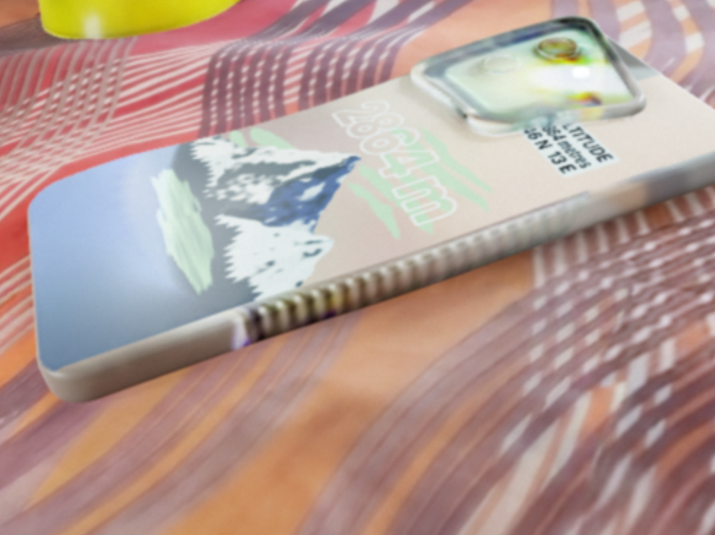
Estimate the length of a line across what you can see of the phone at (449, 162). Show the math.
True size ~ 17.0 cm
Endpoints: (33, 304), (677, 85)
Size in the image = sqrt((677 - 33)**2 + (304 - 85)**2) = 680 px
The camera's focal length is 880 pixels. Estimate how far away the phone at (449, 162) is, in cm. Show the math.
Distance from the camera = focal length * true size / size in the image = 880 * 17.0 / 680 = 22.0 cm
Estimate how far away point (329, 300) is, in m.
0.189
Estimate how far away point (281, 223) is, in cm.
20.7
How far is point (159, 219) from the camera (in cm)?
21.7
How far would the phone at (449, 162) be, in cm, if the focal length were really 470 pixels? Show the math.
Distance from the camera = focal length * true size / size in the image = 470 * 17.0 / 680 = 11.8 cm
